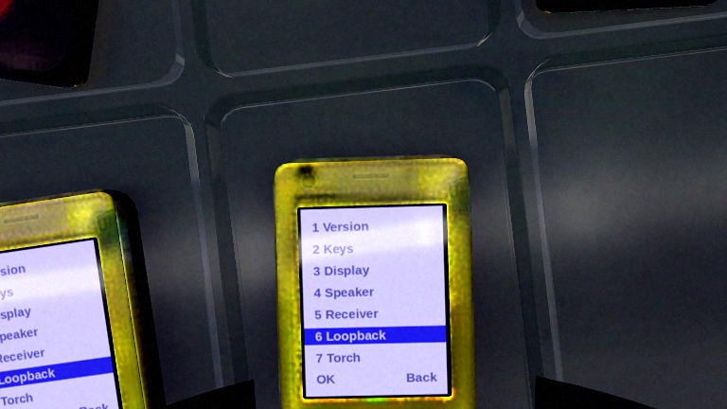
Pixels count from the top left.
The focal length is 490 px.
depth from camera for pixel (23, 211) ~14 centimetres.
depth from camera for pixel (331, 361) ~13 centimetres.
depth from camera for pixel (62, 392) ~14 centimetres.
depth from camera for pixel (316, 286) ~13 centimetres.
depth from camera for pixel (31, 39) ~14 centimetres.
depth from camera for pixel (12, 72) ~14 centimetres.
